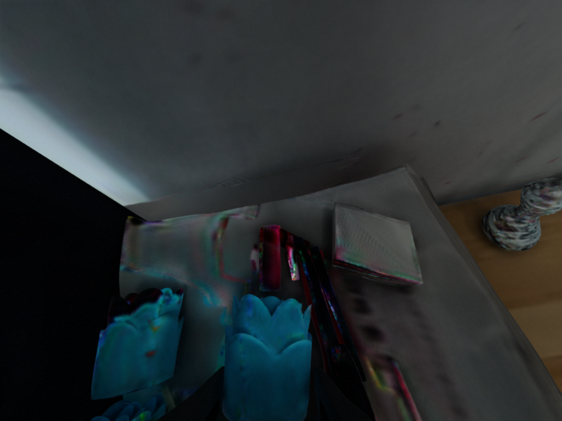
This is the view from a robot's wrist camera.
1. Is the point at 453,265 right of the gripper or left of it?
right
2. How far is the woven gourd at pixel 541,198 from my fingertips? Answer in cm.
35
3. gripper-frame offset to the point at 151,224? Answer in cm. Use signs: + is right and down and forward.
(-12, -8, 8)
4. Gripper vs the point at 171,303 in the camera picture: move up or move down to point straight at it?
up
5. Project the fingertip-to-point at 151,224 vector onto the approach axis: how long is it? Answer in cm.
8
